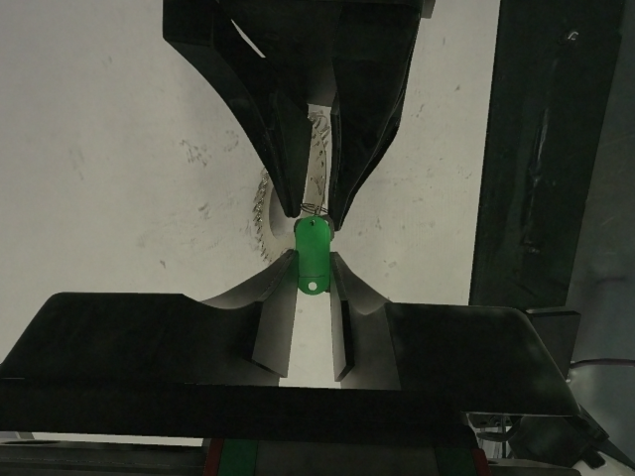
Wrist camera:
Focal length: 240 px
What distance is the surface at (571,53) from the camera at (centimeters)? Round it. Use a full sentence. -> Measured from the camera, the surface at (571,53) is 27 cm away.
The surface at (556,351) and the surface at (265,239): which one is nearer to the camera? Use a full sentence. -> Of the two, the surface at (556,351) and the surface at (265,239), the one nearest the camera is the surface at (265,239).
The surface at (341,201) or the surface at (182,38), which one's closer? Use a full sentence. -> In the comparison between the surface at (182,38) and the surface at (341,201), the closer to the camera is the surface at (182,38).
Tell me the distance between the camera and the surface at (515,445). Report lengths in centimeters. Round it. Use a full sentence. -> From the lens, the surface at (515,445) is about 26 cm away.
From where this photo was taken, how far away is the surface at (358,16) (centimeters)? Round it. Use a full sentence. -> From where the picture was taken, the surface at (358,16) is about 7 cm away.
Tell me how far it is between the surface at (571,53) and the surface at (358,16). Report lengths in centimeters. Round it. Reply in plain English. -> Straight-line distance, the surface at (571,53) to the surface at (358,16): 37 cm.
